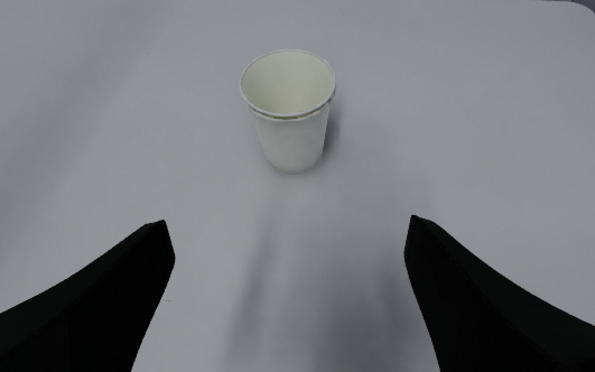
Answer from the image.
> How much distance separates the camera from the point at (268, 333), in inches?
9.4 inches from the camera.
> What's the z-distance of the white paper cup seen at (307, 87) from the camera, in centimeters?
The white paper cup seen at (307, 87) sits about 29.1 centimeters away.
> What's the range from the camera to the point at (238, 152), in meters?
Maybe 0.326 meters.
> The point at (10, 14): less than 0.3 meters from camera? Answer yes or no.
No
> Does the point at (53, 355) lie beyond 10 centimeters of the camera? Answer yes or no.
No
